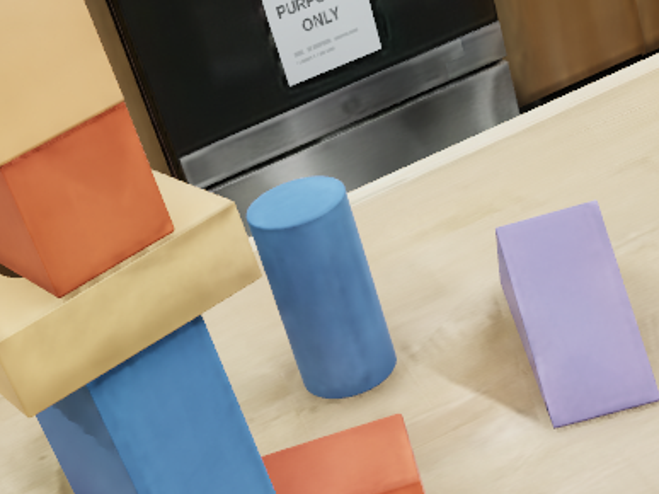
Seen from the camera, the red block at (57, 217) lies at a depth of 31.9 centimeters.
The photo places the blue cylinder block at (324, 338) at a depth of 48.8 centimeters.
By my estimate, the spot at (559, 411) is 44.8 centimeters from the camera.
